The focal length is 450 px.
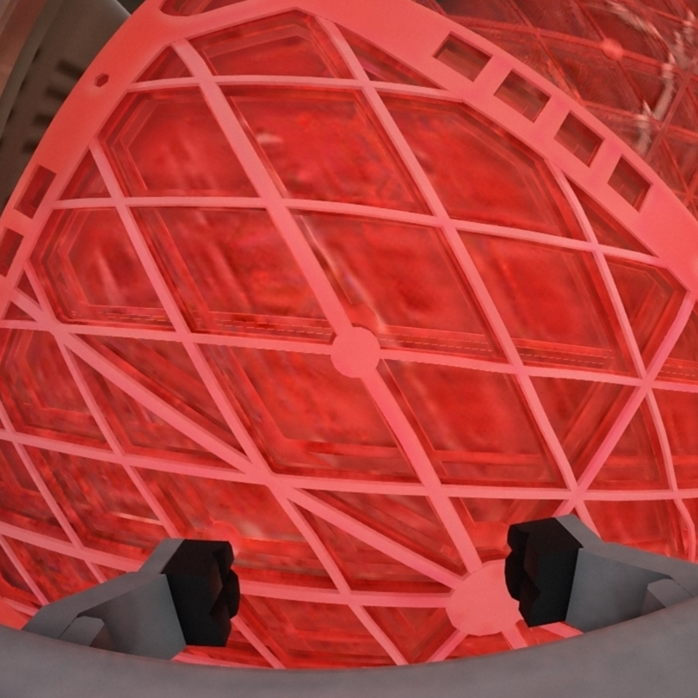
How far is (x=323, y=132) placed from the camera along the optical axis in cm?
13.7

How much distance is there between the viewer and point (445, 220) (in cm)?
11.5

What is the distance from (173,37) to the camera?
11.0 cm

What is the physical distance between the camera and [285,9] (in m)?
0.110

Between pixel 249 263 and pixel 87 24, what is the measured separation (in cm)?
14.6

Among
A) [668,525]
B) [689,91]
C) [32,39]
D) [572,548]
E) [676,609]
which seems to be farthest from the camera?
[689,91]

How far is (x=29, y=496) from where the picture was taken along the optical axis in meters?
0.140

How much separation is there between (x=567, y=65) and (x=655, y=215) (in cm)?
14.6

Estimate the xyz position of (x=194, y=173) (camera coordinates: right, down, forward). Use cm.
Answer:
(-5.2, -6.0, 13.8)

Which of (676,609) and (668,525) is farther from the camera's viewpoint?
(668,525)

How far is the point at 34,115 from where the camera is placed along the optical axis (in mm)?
144

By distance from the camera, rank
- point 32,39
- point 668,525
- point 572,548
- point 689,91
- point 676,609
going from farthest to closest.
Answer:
point 689,91 > point 668,525 > point 32,39 > point 572,548 > point 676,609

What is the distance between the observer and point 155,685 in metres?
0.032

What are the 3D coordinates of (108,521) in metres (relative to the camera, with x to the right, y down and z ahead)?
(-0.089, 0.062, 0.139)

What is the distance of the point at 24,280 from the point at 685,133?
31.7 centimetres

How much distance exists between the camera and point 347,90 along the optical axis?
0.117 meters

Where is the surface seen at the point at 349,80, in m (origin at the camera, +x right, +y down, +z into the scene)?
(0.000, -0.077, 0.112)

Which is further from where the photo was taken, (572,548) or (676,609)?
(572,548)

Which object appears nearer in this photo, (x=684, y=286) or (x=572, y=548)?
(x=572, y=548)

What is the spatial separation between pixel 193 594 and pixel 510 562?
6.6cm

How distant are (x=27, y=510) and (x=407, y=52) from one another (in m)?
0.209

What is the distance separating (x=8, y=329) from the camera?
0.401 feet

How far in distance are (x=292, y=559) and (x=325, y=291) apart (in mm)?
101
